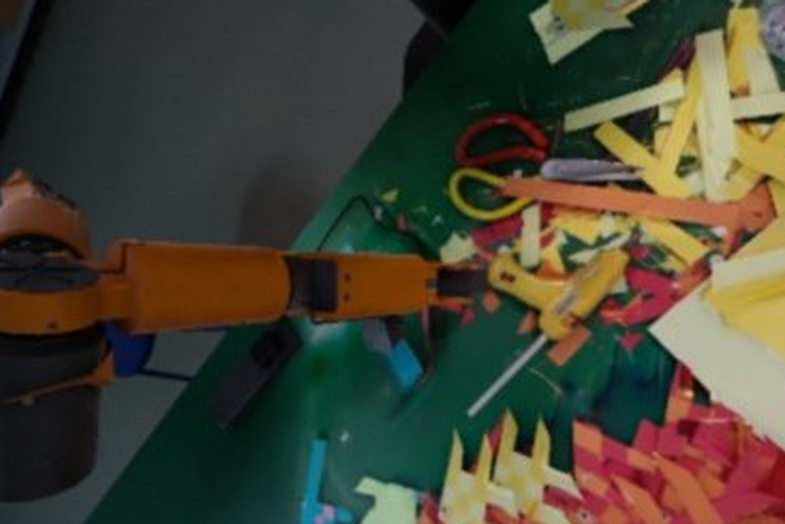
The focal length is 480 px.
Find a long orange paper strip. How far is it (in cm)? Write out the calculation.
Position in the image: (670, 206)
Edge pixels: (505, 183), (737, 216)
Apparent size = sqrt((737 - 505)^2 + (216 - 183)^2) = 234 px
Physical size: about 21.0 cm
Distance from the camera = focal length * physical size / apparent size = 480 * 21.0 / 234 = 43.1 cm
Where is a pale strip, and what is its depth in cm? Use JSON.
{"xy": [593, 116], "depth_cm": 47.3}
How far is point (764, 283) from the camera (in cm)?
40.0
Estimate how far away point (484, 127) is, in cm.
53.1
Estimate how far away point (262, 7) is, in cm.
178.6
